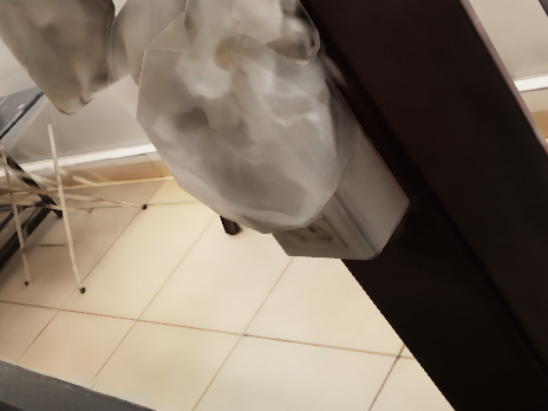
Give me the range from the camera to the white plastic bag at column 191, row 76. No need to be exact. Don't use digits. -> fourteen inches
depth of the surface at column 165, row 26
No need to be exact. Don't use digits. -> fifteen inches
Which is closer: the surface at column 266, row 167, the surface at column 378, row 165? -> the surface at column 266, row 167
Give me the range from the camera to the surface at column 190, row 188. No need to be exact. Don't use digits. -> seventeen inches
